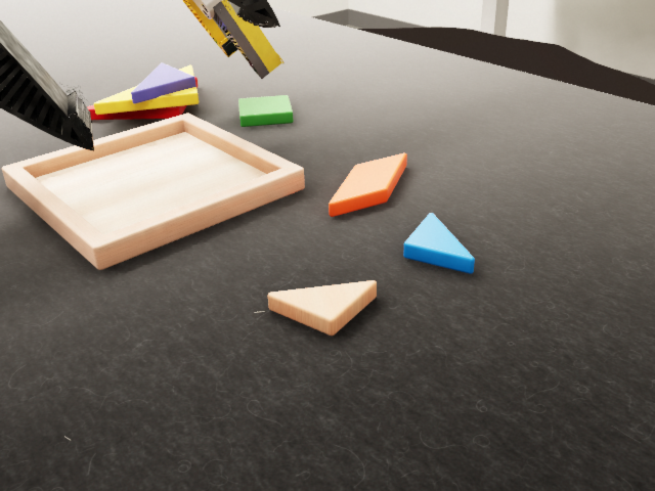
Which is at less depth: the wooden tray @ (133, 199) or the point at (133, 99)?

Should be the wooden tray @ (133, 199).

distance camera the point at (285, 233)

I'd say 343 millimeters.

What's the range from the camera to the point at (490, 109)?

482 millimeters, roughly.

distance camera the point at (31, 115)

Around 213 millimeters.

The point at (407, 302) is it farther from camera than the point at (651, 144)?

No

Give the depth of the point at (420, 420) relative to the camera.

Looks like 233 millimeters.

